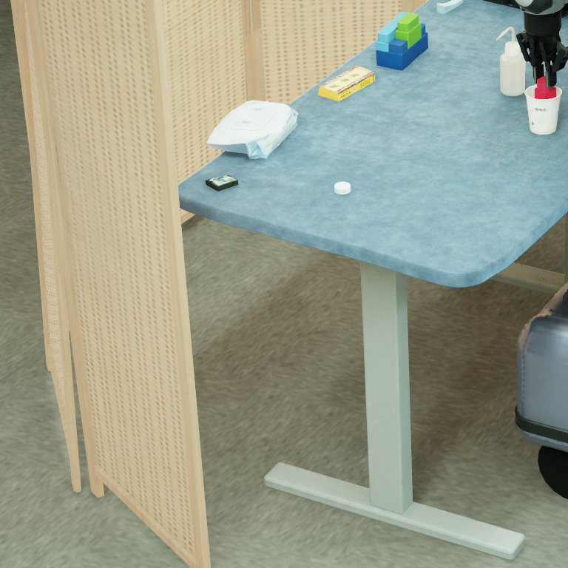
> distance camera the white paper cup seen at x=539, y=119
4.64 metres.
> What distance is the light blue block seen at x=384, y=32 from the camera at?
4.94 metres.
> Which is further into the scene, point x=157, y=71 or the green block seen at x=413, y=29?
The green block seen at x=413, y=29.
